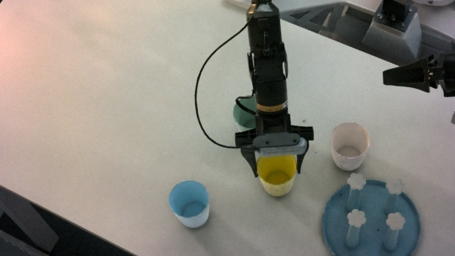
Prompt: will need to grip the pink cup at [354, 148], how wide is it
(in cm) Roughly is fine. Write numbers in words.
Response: Eight centimetres

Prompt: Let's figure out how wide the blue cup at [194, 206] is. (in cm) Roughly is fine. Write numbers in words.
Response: Eight centimetres

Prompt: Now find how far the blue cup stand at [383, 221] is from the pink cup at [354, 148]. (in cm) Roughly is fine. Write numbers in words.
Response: Sixteen centimetres

